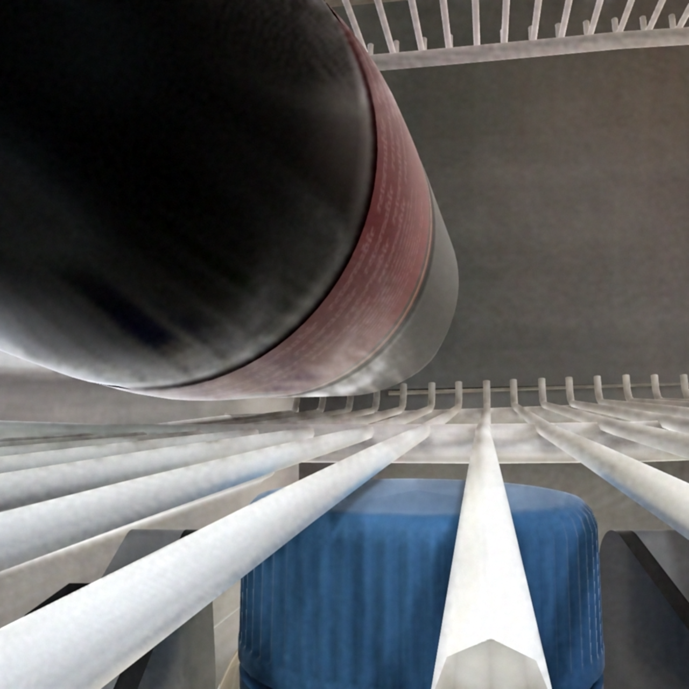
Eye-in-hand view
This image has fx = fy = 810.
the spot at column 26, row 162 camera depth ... 3 in
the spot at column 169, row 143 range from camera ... 4 in
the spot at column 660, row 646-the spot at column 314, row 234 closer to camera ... the spot at column 660, row 646
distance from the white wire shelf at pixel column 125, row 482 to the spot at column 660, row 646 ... 2 in
